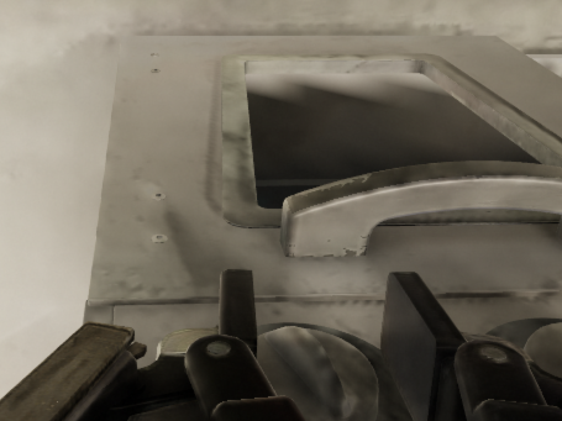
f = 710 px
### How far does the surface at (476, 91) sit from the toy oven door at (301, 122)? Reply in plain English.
They're about 3.9 in apart.

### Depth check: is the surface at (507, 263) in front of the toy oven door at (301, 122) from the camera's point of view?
Yes

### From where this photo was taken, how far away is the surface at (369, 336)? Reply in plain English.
Maybe 8.1 in.

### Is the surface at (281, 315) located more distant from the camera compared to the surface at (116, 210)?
No

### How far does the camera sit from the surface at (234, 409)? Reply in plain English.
Somewhere near 3.9 in.

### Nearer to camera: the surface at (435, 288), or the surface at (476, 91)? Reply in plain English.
Going with the surface at (435, 288).

